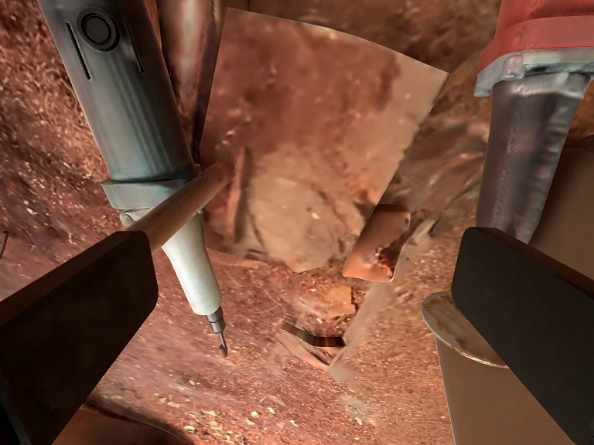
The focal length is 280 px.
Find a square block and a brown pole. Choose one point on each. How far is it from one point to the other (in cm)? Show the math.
Square block: pixel (279, 107), depth ≈ 19.9 cm
Brown pole: pixel (163, 225), depth ≈ 15.3 cm
Gap in the image plane ≈ 10.4 cm
Depth gap = 19.9 − 15.3 = 4.6 cm
Straight-line distance = √(gap in the image plane² + depth gap²) = √(10.4² + 4.6²) = 11.4 cm
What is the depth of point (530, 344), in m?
0.05
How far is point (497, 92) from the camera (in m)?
0.18
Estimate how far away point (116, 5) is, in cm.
16.8
